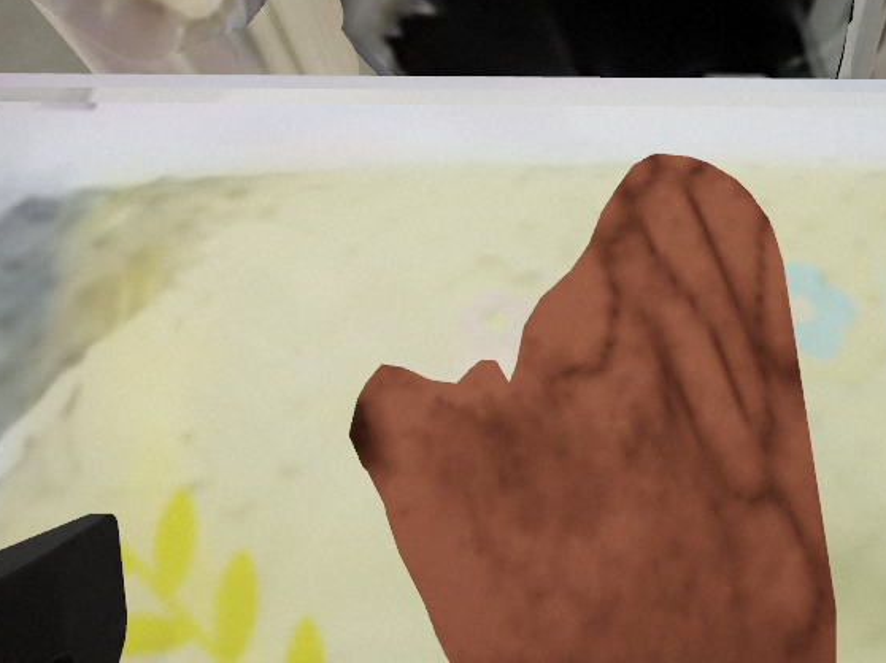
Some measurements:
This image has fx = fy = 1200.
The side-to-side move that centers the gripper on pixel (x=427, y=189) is 0.8 inches left.
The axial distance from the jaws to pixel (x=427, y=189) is 4.3 inches.
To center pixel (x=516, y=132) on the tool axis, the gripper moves 0.2 inches left and 0.5 inches up.
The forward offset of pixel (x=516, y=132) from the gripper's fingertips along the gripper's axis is 5.0 inches.
